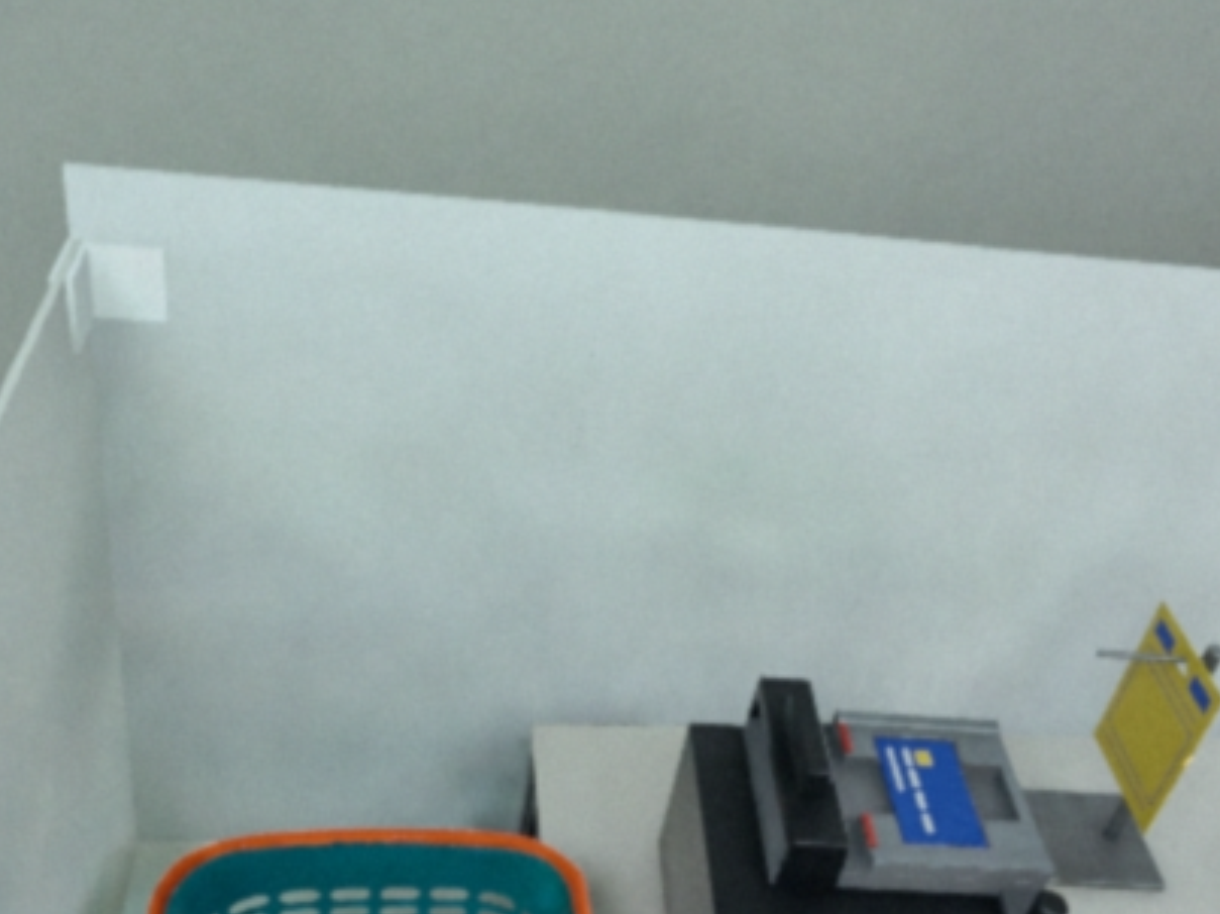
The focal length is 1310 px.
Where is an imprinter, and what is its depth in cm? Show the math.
Position in the image: (815, 785)
Opposite edges: (750, 780), (1043, 844)
Size in pixels = √((1043 - 750)² + (844 - 780)²) = 300 px
Actual size ≈ 18.7 cm
Depth = focal length × actual size / size in pixels = 1310 × 18.7 / 300 = 81.7 cm
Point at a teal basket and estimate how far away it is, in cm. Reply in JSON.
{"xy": [428, 864], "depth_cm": 89.3}
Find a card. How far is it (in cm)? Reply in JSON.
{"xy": [918, 803], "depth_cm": 83.5}
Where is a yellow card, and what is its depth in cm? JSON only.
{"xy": [1173, 724], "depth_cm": 92.7}
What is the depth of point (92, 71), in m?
1.53
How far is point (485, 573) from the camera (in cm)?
94.9
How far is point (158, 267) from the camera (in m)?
0.77
